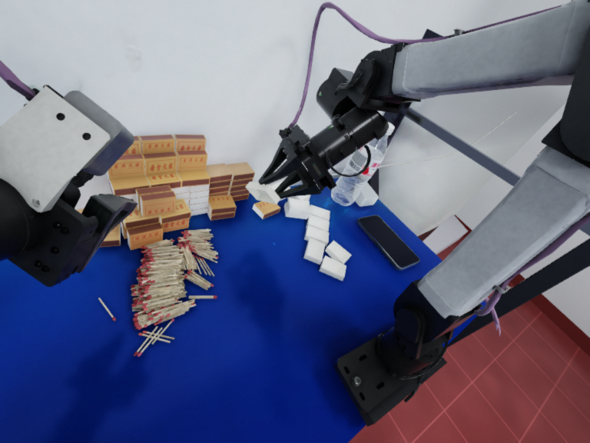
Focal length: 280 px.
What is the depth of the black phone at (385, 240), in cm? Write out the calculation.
True size ~ 16.1 cm
Endpoints: (363, 217), (410, 266)
Size in the image = sqrt((410 - 363)**2 + (266 - 217)**2) = 68 px
Depth = focal length * true size / size in the image = 280 * 16.1 / 68 = 66.3 cm
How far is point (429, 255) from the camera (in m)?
0.706
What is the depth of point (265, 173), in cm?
45.2
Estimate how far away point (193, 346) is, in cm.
38.6
